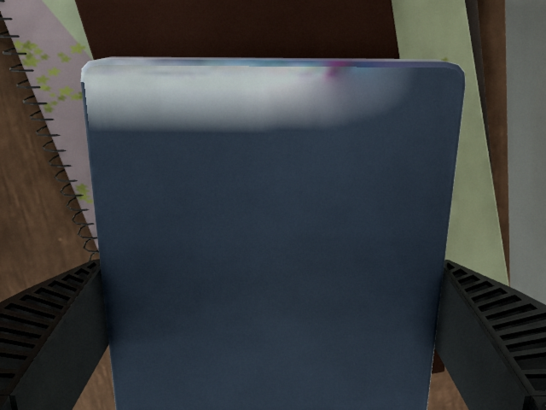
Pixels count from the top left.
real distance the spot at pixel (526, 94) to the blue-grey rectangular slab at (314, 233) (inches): 8.9
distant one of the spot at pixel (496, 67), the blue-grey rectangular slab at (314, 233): spot at pixel (496, 67)
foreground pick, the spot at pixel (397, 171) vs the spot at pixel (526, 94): spot at pixel (397, 171)
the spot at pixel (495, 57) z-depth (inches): 10.5
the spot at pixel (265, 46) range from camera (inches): 7.5
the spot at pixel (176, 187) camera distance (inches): 6.1
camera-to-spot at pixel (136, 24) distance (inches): 7.4
